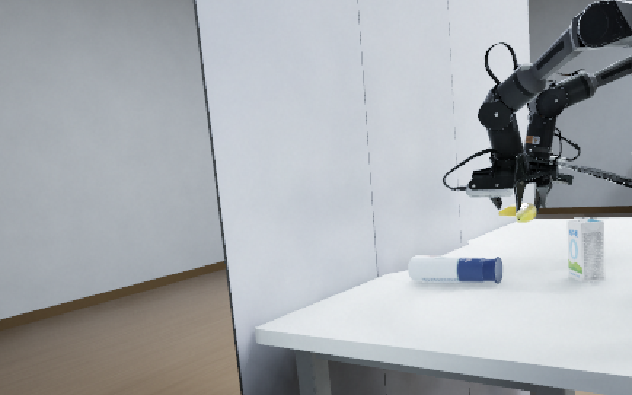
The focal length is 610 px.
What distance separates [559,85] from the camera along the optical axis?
124.2cm

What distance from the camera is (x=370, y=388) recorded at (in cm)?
122.9

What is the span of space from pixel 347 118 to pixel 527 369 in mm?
634

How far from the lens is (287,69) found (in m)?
1.053

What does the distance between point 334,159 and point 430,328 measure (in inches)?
15.98

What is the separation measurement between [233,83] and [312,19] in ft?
0.776

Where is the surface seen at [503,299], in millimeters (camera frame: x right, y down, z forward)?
(307, 167, 975)

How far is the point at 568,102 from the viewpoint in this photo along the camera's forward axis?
1233 mm

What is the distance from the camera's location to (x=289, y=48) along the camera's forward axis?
3.469 ft

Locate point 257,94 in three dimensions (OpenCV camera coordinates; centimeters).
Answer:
(-9.1, -16.2, 99.6)

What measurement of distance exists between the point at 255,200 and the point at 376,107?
0.397 m

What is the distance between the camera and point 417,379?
137.6 cm

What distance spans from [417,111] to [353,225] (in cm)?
35.2

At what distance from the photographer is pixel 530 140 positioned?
1260 millimetres

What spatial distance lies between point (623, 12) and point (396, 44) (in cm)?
55.3

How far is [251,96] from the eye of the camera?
3.233 feet

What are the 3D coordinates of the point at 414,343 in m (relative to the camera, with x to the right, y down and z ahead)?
(0.133, 0.196, 0.807)

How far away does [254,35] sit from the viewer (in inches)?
39.12
